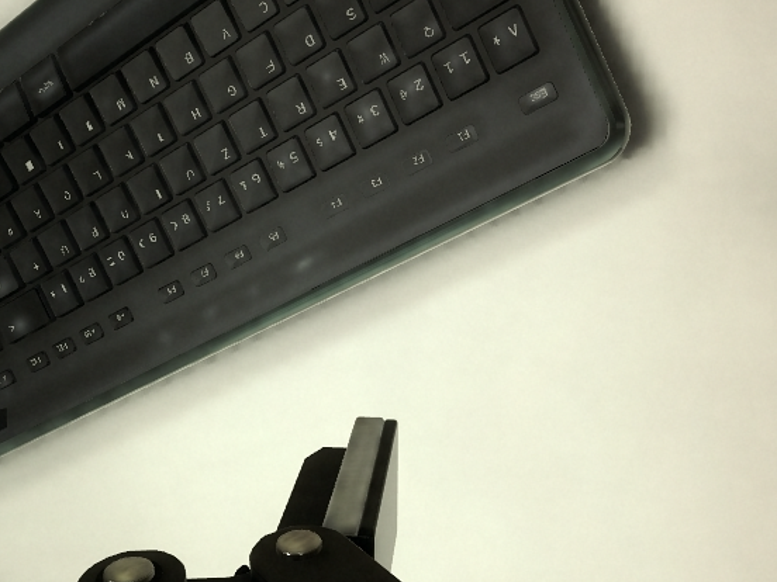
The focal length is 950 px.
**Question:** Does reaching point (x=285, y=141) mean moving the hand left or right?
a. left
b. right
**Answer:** a.

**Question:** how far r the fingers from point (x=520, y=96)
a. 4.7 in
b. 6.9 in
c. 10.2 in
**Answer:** b.

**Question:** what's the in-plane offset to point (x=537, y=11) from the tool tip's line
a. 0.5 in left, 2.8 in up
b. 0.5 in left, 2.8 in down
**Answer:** a.

